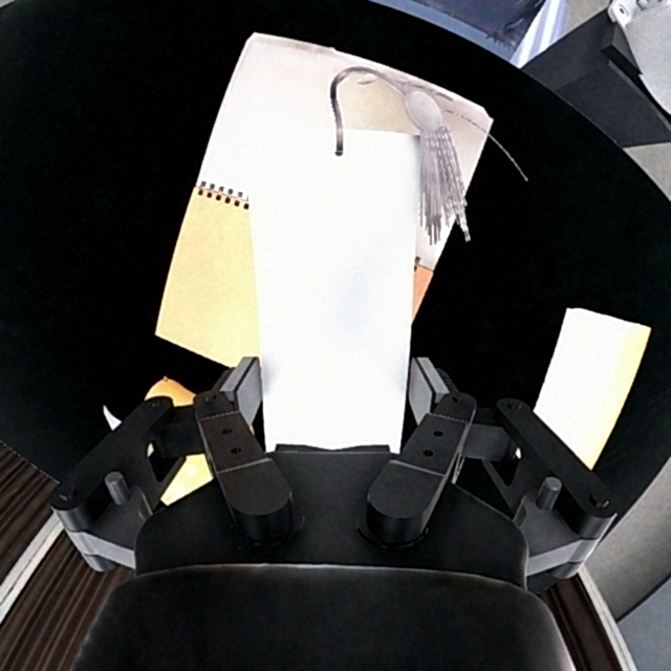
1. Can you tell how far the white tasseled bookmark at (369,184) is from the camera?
12.6 centimeters
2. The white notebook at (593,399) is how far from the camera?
31.1 centimeters
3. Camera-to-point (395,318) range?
14.3 centimeters
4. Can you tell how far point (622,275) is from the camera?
26.9 centimeters
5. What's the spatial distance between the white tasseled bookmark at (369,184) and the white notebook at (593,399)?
36.9 centimeters
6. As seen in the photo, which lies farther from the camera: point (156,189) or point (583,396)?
Point (583,396)
